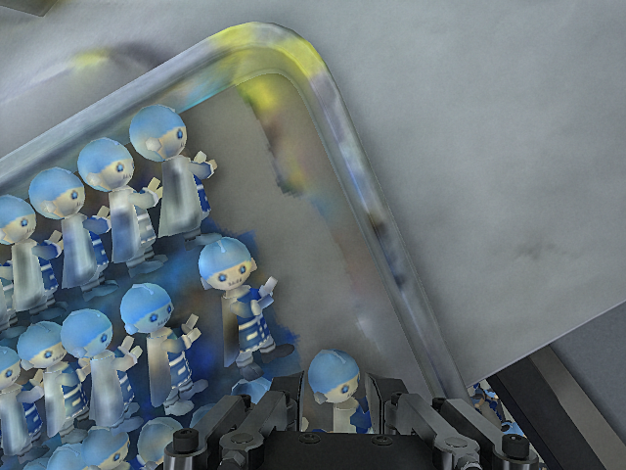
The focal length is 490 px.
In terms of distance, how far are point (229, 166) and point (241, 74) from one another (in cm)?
4.2

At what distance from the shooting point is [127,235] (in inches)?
8.53

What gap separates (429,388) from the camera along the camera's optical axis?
0.761 ft

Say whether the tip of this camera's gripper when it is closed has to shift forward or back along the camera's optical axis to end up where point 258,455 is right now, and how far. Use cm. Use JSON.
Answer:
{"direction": "back", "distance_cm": 11.3}

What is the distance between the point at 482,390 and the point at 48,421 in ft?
1.727

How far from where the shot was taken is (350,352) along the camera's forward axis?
23.7 cm

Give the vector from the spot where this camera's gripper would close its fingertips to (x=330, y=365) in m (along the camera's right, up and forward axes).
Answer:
(-0.003, 0.008, -0.011)

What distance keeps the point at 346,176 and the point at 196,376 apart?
0.137m

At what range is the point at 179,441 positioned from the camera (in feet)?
0.368

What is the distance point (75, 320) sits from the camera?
0.237 m

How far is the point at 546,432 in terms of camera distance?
0.557m

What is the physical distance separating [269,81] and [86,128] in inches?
3.36

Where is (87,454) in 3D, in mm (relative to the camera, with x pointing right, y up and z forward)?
(-116, -113, 251)

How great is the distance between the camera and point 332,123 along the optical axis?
195 mm

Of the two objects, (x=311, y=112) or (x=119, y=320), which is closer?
(x=311, y=112)

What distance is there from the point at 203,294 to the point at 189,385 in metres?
0.047

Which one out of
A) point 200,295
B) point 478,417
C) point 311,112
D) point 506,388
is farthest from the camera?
point 506,388

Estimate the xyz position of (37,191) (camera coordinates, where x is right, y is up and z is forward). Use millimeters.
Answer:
(-125, 20, 222)

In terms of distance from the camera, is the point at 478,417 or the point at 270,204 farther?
the point at 270,204

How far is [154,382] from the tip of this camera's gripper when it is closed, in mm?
85

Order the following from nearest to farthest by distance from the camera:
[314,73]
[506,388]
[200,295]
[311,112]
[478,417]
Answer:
[478,417] → [314,73] → [311,112] → [200,295] → [506,388]

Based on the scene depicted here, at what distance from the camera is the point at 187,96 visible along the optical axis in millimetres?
219

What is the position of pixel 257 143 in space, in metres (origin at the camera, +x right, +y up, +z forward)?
(-0.025, 0.042, 0.225)

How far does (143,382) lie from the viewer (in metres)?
0.269

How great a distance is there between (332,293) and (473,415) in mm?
106

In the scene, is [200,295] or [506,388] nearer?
[200,295]

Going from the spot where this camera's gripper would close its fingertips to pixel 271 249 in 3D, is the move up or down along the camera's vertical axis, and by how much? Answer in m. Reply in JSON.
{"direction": "up", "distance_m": 0.060}
